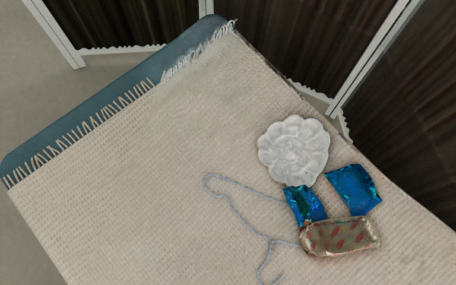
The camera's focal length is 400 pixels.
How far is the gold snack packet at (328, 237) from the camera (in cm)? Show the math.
Physical span ≈ 17.1 cm
Edges: (299, 239), (378, 235)
Span in pixels = √((378 - 299)² + (239 - 235)²) = 79 px
Depth = focal length · physical span / span in pixels = 400 · 17.1 / 79 = 86.6 cm
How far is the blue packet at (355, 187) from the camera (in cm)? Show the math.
Physical span ≈ 11.5 cm
Edges: (342, 167), (370, 210)
Span in pixels = √((370 - 342)² + (210 - 167)²) = 51 px
Depth = focal length · physical span / span in pixels = 400 · 11.5 / 51 = 90.2 cm
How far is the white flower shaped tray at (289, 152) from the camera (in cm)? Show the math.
Physical span ≈ 17.9 cm
Edges: (288, 187), (296, 114)
Span in pixels = √((296 - 288)² + (187 - 114)²) = 73 px
Depth = focal length · physical span / span in pixels = 400 · 17.9 / 73 = 98.1 cm
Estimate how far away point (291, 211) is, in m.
0.907
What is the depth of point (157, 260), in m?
0.876
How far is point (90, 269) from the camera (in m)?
0.868
